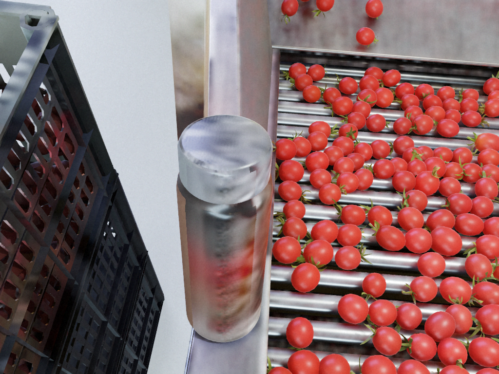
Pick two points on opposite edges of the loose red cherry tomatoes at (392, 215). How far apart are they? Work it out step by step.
Actual size ≈ 24.8 cm
Opposite edges: (278, 215), (488, 215)
Size in pixels = 488 - 278 = 210 px
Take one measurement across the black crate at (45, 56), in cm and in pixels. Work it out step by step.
Actual size ≈ 39.9 cm
Opposite edges: (58, 17), (58, 353)
Size in pixels = 353 - 17 = 336 px
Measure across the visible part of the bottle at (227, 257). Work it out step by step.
Actual size ≈ 6.2 cm
Opposite edges: (181, 256), (265, 258)
Size in pixels = √((265 - 181)² + (258 - 256)²) = 84 px
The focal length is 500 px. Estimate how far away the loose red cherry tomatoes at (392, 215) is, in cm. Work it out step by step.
Distance from the camera = focal length · actual size / size in pixels = 500 · 24.8 / 210 = 59.0 cm
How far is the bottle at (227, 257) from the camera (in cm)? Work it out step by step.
Distance from the camera = focal length · actual size / size in pixels = 500 · 6.2 / 84 = 36.9 cm
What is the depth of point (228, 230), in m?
0.32
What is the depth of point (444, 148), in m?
0.65
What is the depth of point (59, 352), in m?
0.61
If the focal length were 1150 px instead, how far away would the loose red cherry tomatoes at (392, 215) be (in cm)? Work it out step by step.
Distance from the camera = focal length · actual size / size in pixels = 1150 · 24.8 / 210 = 135.8 cm
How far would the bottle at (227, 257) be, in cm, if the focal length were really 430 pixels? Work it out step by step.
Distance from the camera = focal length · actual size / size in pixels = 430 · 6.2 / 84 = 31.7 cm
